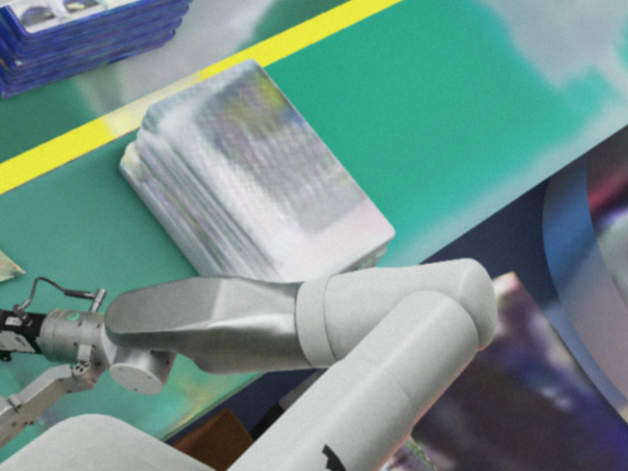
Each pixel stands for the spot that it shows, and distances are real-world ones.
How far is pixel (179, 336) to pixel (469, 462)?
roughly 0.87 metres
I'm wondering how far pixel (300, 200) is from pixel (32, 411).
roughly 0.48 metres
how far away is pixel (274, 93) from the camera in this shot
roughly 1.80 metres
What's the z-distance of pixel (469, 462) from the camera?
roughly 2.08 metres
